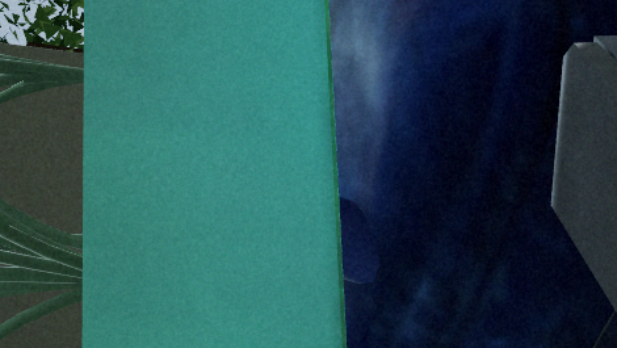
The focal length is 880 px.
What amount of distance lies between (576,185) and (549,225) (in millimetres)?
182

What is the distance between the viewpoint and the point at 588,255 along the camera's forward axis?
7.3 centimetres

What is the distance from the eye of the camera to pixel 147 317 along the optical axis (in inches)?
3.12

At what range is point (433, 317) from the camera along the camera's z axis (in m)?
0.278

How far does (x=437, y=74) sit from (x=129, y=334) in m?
0.186

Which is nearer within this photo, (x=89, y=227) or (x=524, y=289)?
(x=89, y=227)

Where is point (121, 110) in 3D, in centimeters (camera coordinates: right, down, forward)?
(-1.8, -0.6, 8.2)

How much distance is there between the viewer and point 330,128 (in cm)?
8.3

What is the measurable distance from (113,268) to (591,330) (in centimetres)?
22.4

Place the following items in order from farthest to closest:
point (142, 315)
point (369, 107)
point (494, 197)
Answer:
point (369, 107)
point (494, 197)
point (142, 315)

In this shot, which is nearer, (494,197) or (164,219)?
(164,219)

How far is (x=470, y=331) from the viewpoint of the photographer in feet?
0.908

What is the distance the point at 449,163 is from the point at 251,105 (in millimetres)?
178

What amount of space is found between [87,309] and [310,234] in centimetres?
2.1

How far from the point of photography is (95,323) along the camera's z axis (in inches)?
3.11

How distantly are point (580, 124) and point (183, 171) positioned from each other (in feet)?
0.117

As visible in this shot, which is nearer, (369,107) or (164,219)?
(164,219)

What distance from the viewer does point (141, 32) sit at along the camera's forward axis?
3.29 inches

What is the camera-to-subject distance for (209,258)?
0.080 metres

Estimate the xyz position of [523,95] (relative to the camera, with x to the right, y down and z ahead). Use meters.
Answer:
(0.058, -0.021, 0.236)

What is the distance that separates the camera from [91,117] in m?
0.082

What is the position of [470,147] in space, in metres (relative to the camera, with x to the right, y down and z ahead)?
(0.046, -0.007, 0.249)

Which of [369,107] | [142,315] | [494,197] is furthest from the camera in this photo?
[369,107]
